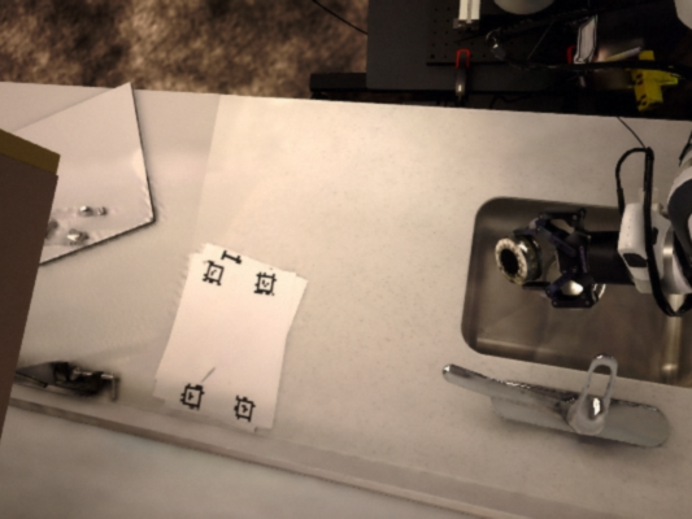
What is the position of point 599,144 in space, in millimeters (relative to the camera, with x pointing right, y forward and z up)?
(415, 811, 188)

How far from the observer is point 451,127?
873mm

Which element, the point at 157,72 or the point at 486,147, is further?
the point at 157,72

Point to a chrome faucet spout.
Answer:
[495, 391]

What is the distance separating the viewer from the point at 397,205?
0.877 metres

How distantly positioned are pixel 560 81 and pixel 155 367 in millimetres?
955

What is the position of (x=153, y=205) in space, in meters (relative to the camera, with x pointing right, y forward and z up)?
(-0.376, 0.992, 0.106)

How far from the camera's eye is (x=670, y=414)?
0.737 meters

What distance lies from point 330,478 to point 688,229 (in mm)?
568

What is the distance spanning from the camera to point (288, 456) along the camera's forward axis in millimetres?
790

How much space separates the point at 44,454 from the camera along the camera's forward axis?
684mm

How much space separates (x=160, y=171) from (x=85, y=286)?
0.270 m

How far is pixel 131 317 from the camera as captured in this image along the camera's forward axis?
3.183 ft

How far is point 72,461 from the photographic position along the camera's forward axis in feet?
2.216

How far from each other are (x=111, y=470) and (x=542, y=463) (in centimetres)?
62.1

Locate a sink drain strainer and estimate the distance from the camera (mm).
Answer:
[516,261], 746 mm

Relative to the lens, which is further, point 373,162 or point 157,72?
point 157,72

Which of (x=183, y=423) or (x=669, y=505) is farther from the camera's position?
(x=183, y=423)

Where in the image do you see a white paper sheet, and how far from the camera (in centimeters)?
(246,305), 91.6 centimeters

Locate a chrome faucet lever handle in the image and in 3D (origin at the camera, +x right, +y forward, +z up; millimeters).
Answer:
[583, 414], at (321, 670, -209)

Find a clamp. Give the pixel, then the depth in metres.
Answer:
[61, 371], 0.956 metres

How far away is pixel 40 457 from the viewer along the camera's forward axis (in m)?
0.673
